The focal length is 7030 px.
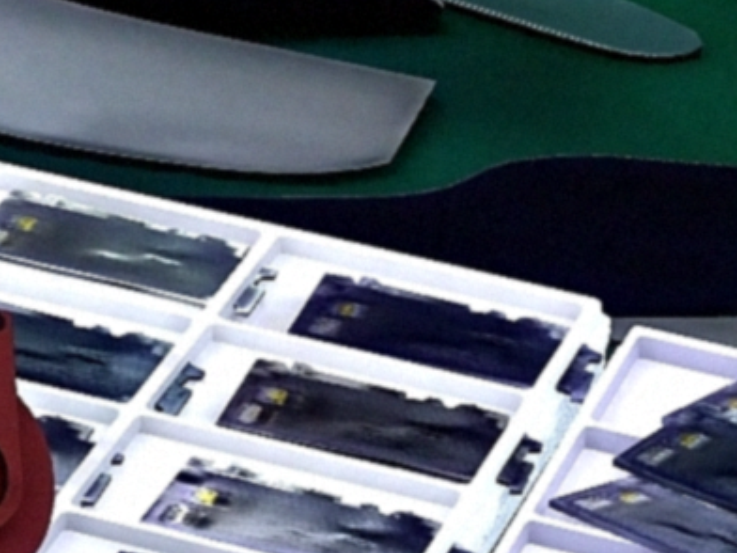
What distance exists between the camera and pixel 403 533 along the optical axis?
243.8 centimetres

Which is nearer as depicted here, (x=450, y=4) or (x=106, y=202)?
(x=106, y=202)

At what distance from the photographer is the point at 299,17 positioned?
9.408ft

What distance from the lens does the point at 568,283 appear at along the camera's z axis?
2.692m

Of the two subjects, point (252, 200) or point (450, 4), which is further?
point (450, 4)

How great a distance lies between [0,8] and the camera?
2827 millimetres

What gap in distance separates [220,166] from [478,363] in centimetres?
22.5

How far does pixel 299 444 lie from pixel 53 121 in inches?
12.34

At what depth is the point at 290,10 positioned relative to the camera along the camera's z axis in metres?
2.869

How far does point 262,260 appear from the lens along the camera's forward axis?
2608 mm

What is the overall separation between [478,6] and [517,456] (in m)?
0.449

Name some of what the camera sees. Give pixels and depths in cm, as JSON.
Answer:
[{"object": "curved silvery sheet", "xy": [121, 72], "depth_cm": 280.1}]

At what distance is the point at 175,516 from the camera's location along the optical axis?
7.971ft

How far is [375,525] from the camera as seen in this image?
2.440 meters

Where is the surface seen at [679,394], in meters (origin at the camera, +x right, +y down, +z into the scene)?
(0.114, 0.043, 2.577)

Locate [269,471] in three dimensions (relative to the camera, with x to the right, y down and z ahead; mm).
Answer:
(-35, 68, 2473)

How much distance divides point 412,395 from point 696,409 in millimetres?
102
